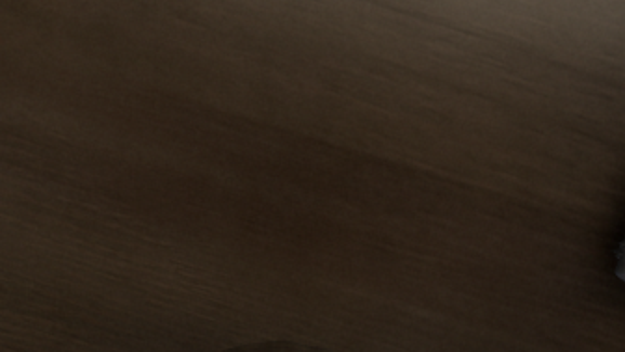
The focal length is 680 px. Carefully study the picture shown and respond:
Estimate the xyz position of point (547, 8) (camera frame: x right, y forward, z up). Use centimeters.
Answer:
(7.3, 21.5, 5.2)

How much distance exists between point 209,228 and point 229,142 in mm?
29

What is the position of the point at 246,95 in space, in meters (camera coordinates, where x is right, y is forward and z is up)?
(-0.021, 0.215, 0.025)

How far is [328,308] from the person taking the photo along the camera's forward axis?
225 millimetres

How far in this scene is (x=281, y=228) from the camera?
0.221 meters

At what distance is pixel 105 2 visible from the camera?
0.689 feet

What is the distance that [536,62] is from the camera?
0.217 m

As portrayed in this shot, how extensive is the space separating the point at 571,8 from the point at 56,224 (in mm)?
178

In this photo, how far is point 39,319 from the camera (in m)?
0.222

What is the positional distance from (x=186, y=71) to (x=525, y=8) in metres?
0.108

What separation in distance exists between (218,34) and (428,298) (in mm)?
110

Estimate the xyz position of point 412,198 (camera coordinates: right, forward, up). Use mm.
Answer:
(32, 221, -7)

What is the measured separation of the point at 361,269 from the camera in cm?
22.3

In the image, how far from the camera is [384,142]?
0.219 m

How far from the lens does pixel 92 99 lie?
0.700 ft

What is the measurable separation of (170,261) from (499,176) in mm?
111

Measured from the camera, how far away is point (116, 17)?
8.30 inches
